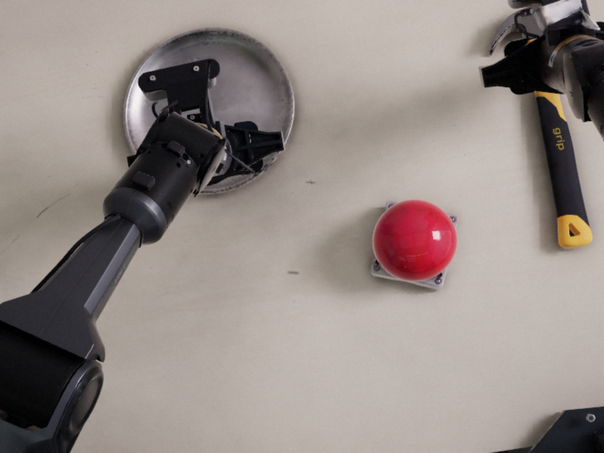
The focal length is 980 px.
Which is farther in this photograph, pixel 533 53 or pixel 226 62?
pixel 226 62

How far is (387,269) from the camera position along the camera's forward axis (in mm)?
1051

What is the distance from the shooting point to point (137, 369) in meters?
1.108

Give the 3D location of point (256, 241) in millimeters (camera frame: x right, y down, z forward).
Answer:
(-52, 18, 1122)

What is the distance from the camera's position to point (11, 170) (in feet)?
3.844

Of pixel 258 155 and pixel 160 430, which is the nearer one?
pixel 258 155

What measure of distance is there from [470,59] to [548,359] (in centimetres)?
35.3

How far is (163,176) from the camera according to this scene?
2.696ft

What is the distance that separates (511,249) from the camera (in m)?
1.089

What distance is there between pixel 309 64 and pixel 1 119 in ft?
1.241

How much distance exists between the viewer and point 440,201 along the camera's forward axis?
110.8 centimetres

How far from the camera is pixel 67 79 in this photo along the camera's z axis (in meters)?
1.187

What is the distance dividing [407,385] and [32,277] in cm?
45.1

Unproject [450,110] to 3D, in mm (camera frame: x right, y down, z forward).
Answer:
(171, -133, 1127)

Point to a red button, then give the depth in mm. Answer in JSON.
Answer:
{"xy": [432, 242], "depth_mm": 1026}

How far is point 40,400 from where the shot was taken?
702 millimetres

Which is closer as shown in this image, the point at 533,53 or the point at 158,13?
the point at 533,53
